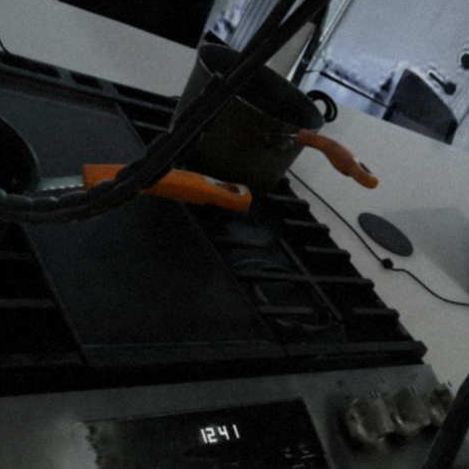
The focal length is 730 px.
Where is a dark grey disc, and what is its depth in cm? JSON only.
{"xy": [399, 246], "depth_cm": 123.3}
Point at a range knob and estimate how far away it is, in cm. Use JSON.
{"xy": [410, 413], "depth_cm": 81.3}
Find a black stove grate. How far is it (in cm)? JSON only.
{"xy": [413, 349], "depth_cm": 92.4}
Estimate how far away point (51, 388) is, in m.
0.576
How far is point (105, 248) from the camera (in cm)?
73.0
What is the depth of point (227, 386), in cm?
69.3
